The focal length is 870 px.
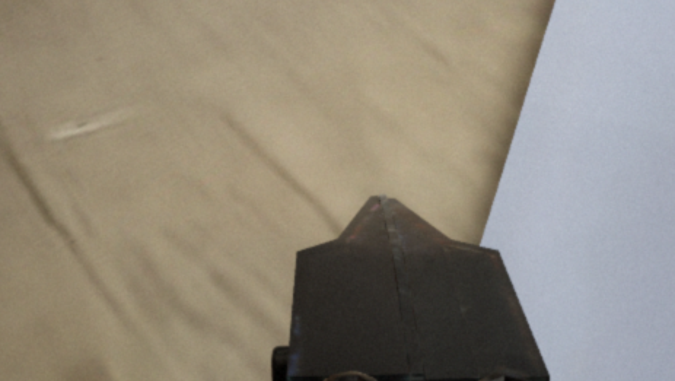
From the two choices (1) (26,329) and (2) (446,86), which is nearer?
(1) (26,329)

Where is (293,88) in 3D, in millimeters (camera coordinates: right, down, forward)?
(-10, -23, 198)

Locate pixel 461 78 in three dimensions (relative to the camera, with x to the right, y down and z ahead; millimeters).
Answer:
(28, -26, 199)

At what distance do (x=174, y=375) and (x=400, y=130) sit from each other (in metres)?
0.071

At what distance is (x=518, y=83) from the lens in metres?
0.198

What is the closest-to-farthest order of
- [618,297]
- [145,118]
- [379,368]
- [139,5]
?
[379,368], [618,297], [145,118], [139,5]

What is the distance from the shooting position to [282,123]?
0.193m

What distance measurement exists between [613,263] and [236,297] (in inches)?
2.86

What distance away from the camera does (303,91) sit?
19.8 centimetres

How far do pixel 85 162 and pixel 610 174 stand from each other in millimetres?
111

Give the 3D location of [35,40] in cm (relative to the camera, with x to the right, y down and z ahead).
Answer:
(-7.2, -3.6, 20.8)

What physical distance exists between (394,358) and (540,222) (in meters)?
0.099

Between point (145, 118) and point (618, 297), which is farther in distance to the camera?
point (145, 118)

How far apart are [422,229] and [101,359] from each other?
3.06 inches

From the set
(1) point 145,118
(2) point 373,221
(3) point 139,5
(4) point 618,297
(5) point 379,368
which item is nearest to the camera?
(5) point 379,368

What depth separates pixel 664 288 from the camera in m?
0.165

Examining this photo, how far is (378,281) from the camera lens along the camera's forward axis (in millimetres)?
95

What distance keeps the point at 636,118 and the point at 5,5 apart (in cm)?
15.2

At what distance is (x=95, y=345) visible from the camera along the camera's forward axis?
163 millimetres

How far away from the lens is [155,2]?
0.215 meters

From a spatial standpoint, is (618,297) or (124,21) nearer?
(618,297)

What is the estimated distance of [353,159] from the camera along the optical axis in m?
0.187

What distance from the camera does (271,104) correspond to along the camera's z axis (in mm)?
196
